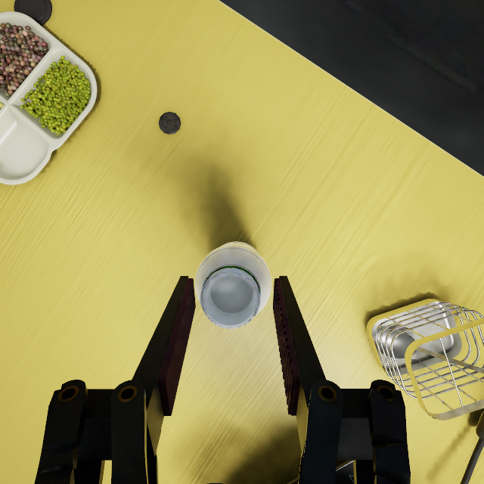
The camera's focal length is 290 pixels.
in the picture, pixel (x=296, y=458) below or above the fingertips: below
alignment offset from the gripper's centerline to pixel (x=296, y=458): 7.2 cm right; 29.4 cm down
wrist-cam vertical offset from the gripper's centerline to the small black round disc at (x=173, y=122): 7.9 cm up
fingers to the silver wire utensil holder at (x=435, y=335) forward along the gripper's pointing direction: 5.6 cm
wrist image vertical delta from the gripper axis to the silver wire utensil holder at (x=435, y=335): 8.8 cm down
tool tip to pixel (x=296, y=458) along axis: 6.3 cm
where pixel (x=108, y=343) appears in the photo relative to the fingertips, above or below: below
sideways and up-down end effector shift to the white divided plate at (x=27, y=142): 25.3 cm left; 5.7 cm up
